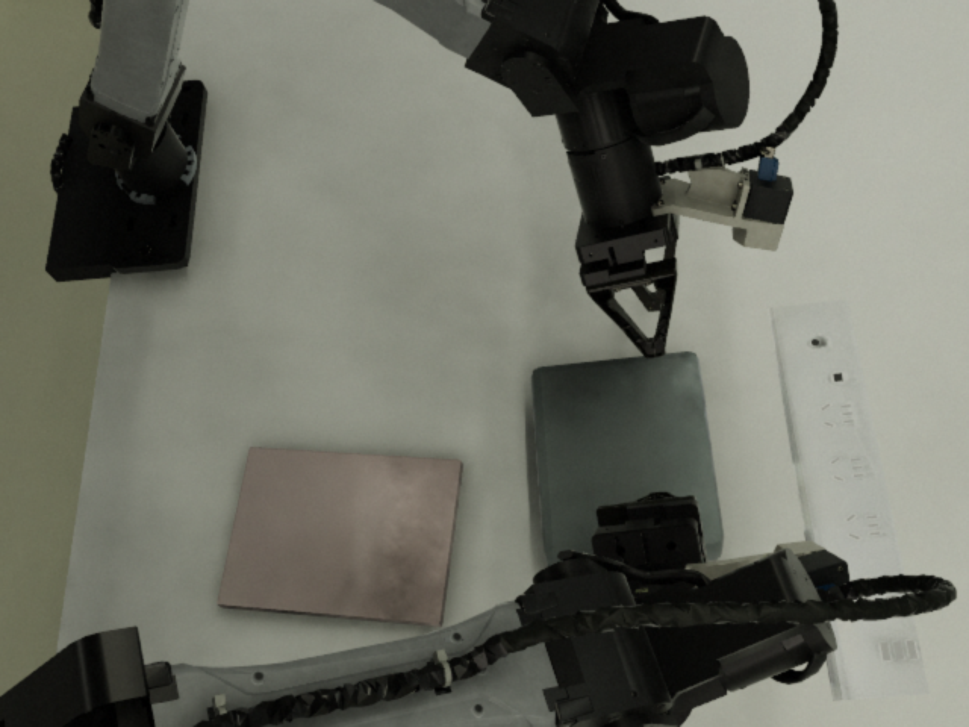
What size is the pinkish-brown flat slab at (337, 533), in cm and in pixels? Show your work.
True span ≈ 17.6 cm
Edge pixels: (233, 524), (452, 543)
Span in pixels = sqrt((452 - 233)^2 + (543 - 524)^2) = 220 px
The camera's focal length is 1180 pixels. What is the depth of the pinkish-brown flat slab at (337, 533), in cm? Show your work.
Depth = focal length * true span / span in pixels = 1180 * 17.6 / 220 = 94.4 cm
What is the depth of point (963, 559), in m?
0.849
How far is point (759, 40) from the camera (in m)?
1.068
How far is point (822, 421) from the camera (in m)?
0.907
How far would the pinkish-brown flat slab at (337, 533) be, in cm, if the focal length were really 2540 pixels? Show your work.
Depth = focal length * true span / span in pixels = 2540 * 17.6 / 220 = 203.2 cm
